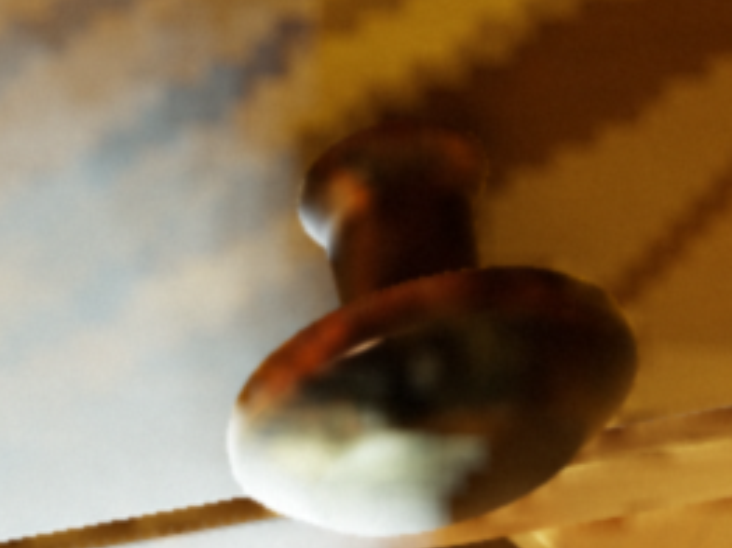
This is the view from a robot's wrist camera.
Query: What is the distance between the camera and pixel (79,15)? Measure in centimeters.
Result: 8.7 centimeters
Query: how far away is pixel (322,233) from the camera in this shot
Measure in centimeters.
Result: 10.0 centimeters
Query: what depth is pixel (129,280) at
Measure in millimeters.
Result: 108 millimeters
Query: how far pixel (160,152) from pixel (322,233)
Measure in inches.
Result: 0.4 inches
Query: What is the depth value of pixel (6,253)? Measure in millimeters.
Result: 104 millimeters
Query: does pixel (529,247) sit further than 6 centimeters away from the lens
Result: yes
